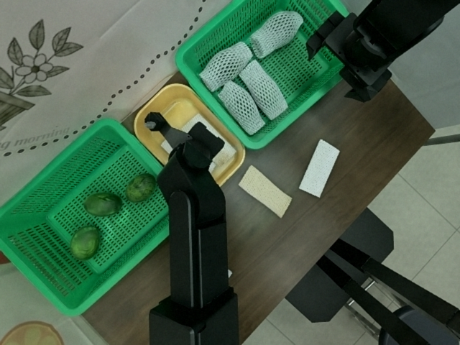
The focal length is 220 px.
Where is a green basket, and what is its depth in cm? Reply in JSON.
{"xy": [83, 298], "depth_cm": 46.2}
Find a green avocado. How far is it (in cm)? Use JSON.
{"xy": [108, 208], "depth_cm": 49.1}
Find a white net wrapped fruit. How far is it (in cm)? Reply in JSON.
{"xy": [264, 97], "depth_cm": 50.0}
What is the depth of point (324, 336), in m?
1.33
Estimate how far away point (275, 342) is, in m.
1.32
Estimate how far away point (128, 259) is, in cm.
45.4
